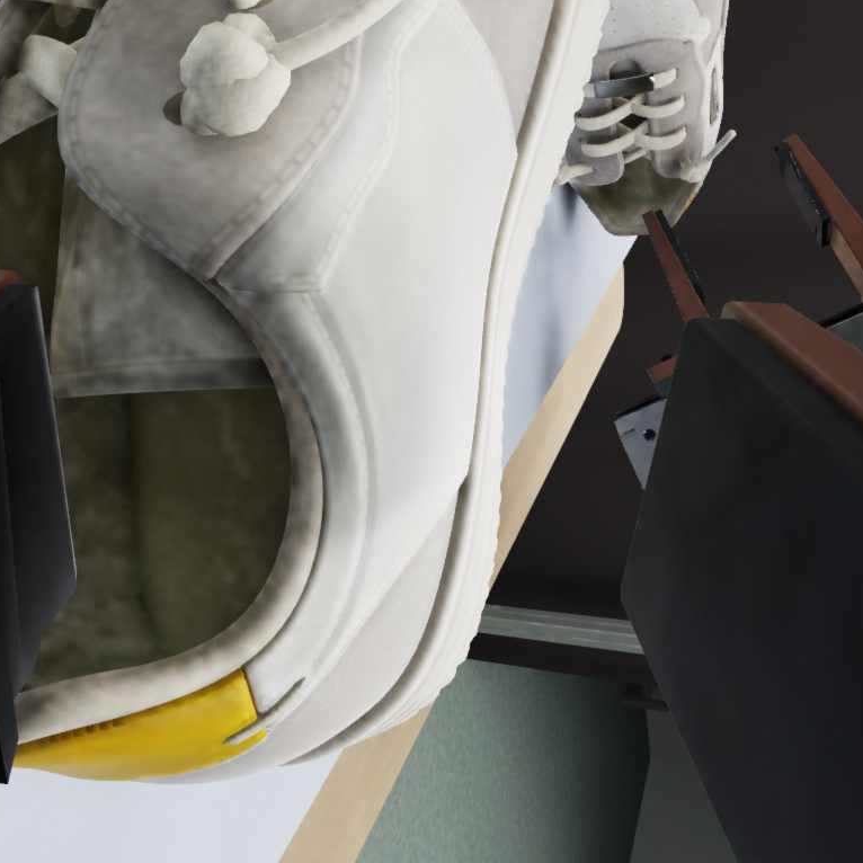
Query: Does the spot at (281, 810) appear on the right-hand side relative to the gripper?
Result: No.
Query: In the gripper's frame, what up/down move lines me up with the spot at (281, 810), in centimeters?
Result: down by 12.3
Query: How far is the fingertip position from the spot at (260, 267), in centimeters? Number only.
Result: 1.7
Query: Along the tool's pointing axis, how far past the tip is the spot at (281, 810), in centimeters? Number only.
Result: 6.7
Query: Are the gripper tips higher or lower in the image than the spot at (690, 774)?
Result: Higher.
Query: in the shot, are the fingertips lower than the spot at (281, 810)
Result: No.
